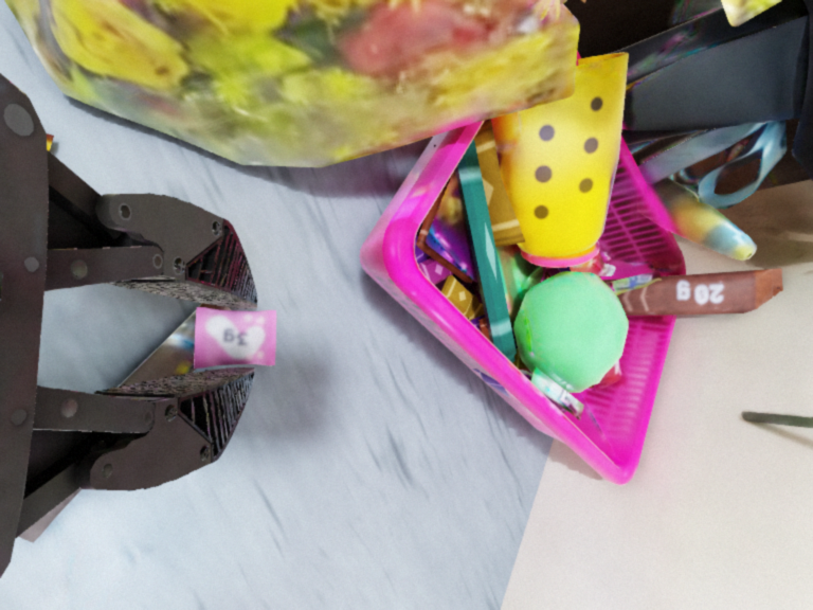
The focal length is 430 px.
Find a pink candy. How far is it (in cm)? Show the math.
Position in the image: (259, 344)
Edge pixels: (194, 337), (276, 337)
Size in pixels = 276 − 194 = 82 px
Physical size ≈ 3.5 cm
Depth = focal length × physical size ÷ size in pixels = 430 × 3.5 ÷ 82 = 18.4 cm
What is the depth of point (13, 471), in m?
0.066
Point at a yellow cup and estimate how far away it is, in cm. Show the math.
Position in the image: (576, 160)
Edge pixels: (496, 151), (618, 163)
Size in pixels = √((618 − 496)² + (163 − 151)²) = 123 px
Physical size ≈ 8.1 cm
Depth = focal length × physical size ÷ size in pixels = 430 × 8.1 ÷ 123 = 28.3 cm
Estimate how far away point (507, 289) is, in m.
0.357
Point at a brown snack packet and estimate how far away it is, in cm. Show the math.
Position in the image: (741, 298)
Edge pixels: (699, 274), (701, 314)
Size in pixels = √((701 − 699)² + (314 − 274)²) = 40 px
Physical size ≈ 3.6 cm
Depth = focal length × physical size ÷ size in pixels = 430 × 3.6 ÷ 40 = 38.7 cm
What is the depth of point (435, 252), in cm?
30.3
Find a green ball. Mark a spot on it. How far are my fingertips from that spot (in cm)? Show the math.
Where the fingertips would meet: at (246, 337), depth ≈ 19.8 cm
Green ball: at (580, 314), depth ≈ 31.3 cm
Forward = object depth − fingertip depth = 31.3 − 19.8 = 11.5 cm
Right of the fingertips ≈ 19.9 cm
Down from the fingertips ≈ -0.9 cm
Straight-line distance = √(forward² + right² + down²) = √(11.5² + 19.9² + (-0.9)²) = 23.0 cm
